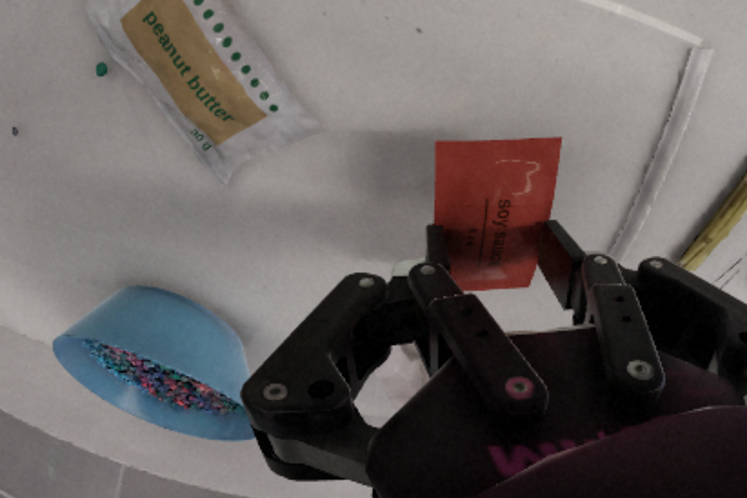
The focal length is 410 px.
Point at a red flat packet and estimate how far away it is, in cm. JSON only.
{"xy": [497, 193], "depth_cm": 15.3}
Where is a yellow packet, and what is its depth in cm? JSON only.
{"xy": [718, 222], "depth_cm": 22.0}
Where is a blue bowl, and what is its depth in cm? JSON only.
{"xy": [139, 328], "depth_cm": 19.8}
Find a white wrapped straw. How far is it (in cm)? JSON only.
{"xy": [684, 109], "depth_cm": 17.1}
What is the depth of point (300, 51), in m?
0.153
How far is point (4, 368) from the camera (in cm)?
27.7
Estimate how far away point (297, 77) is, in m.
0.160
